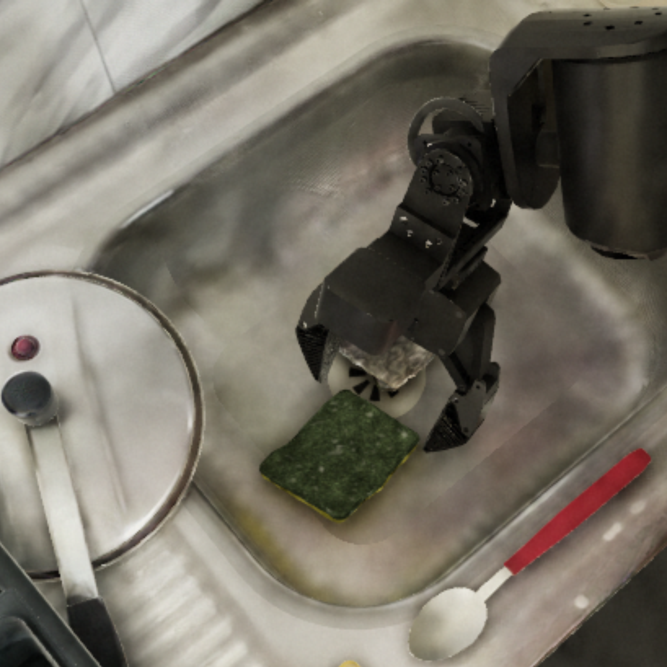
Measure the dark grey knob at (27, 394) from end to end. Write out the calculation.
Physical span: about 3.6 cm
Endpoints: (9, 376), (51, 418)
Apparent span = sqrt((51 - 9)^2 + (418 - 376)^2) = 59 px
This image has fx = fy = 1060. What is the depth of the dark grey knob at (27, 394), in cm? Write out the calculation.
Depth = focal length * physical span / apparent span = 1060 * 3.6 / 59 = 64.7 cm
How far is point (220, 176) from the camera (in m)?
0.78
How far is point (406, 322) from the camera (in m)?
0.60
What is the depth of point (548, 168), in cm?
62.9
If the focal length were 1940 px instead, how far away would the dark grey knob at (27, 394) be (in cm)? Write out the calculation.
Depth = focal length * physical span / apparent span = 1940 * 3.6 / 59 = 118.4 cm
